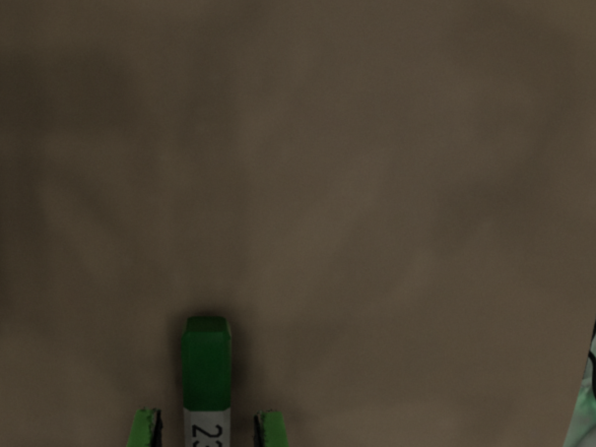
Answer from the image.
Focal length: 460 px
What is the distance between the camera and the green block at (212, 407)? about 140 millimetres
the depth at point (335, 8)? about 140 millimetres
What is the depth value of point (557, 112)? about 162 millimetres
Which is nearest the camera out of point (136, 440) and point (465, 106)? point (136, 440)
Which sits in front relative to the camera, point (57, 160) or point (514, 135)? point (57, 160)
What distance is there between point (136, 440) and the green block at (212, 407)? about 29 millimetres
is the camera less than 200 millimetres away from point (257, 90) yes
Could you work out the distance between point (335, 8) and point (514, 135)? about 81 millimetres
